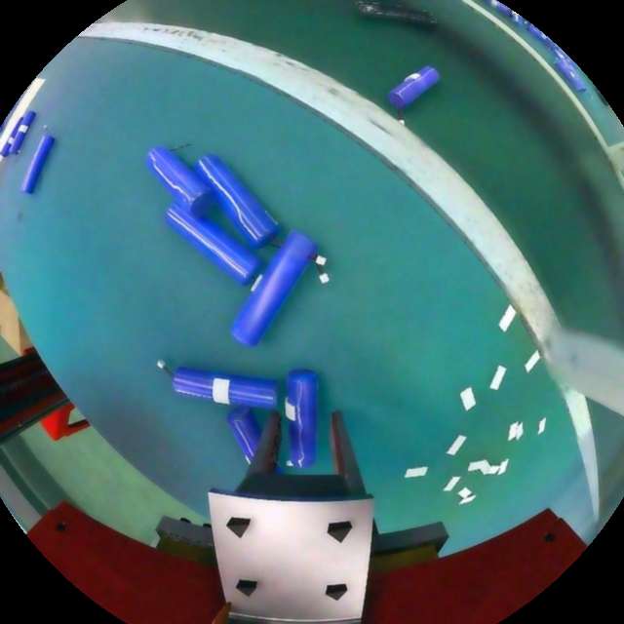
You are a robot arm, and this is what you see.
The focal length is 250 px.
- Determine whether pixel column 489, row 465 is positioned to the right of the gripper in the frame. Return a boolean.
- true
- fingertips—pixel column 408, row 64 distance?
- Right now, pixel column 408, row 64 is 33.0 cm from the gripper tips.
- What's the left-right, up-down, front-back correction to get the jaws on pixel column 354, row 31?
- The three-part move needed to put the fingertips on pixel column 354, row 31 is 4.8 cm right, 36.4 cm up and 4.2 cm forward.
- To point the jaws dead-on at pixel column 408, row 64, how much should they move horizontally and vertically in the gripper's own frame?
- In the tool frame, pointing the fingers straight at pixel column 408, row 64 calls for a shift of 9.9 cm right and 31.2 cm up.
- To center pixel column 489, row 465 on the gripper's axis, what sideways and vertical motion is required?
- To center pixel column 489, row 465 on the tool axis, the gripper moves 17.6 cm right and 8.1 cm down.
